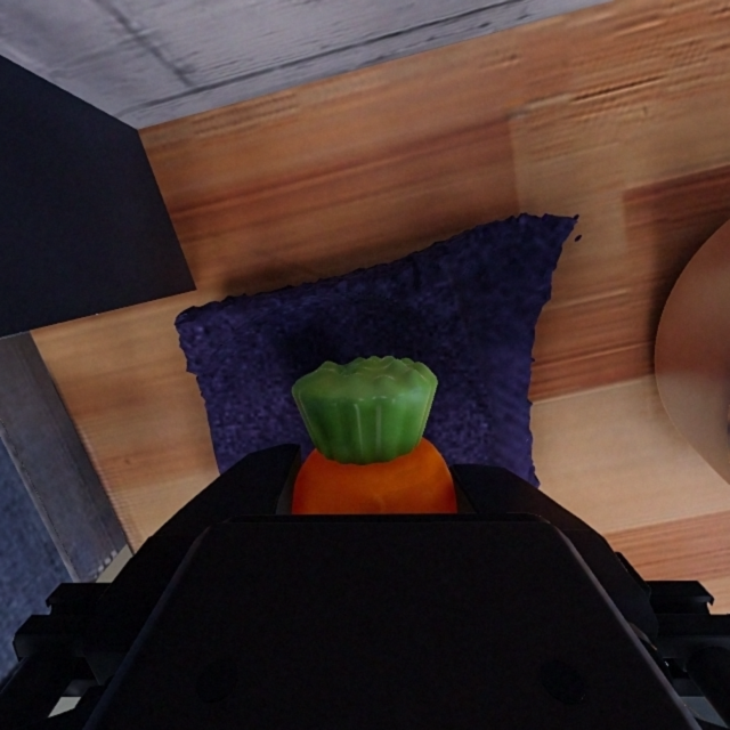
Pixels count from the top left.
**Which is farther out, the spot at x=444, y=441 or the spot at x=180, y=567?**
spot at x=444, y=441

**Which is farther out, the spot at x=429, y=507 or the spot at x=329, y=318?**
spot at x=329, y=318

**Which is farther out, the spot at x=315, y=294 or the spot at x=507, y=455?**
spot at x=507, y=455

**What's the depth of the spot at x=349, y=379 in this frame in mm? Number only.**
76

**Distance, the spot at x=315, y=294 to the spot at x=444, y=441 in mm? Number only.**
60

